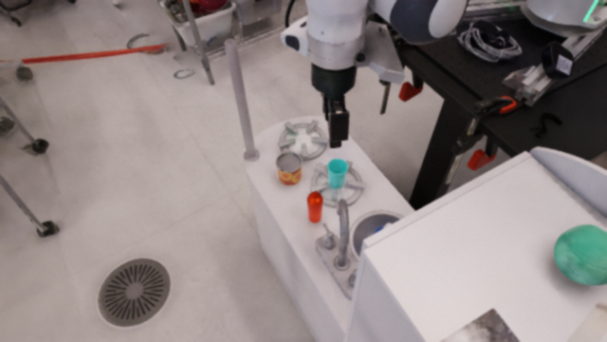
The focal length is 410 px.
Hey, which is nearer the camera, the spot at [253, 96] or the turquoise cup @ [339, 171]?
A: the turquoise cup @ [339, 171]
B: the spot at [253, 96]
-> A
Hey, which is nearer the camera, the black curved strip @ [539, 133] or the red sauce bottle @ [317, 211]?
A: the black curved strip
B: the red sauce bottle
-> A
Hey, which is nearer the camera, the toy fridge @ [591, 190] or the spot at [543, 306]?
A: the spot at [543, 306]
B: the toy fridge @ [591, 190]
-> A
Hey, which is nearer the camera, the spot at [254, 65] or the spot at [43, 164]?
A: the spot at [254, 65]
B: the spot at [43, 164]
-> B
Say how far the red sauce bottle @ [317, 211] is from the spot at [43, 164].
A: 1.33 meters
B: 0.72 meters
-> A
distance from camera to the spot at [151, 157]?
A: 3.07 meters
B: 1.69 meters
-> B
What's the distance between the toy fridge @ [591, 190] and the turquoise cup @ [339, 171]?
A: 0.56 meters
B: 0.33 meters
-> A
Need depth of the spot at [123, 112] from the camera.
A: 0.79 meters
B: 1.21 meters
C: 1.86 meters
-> C
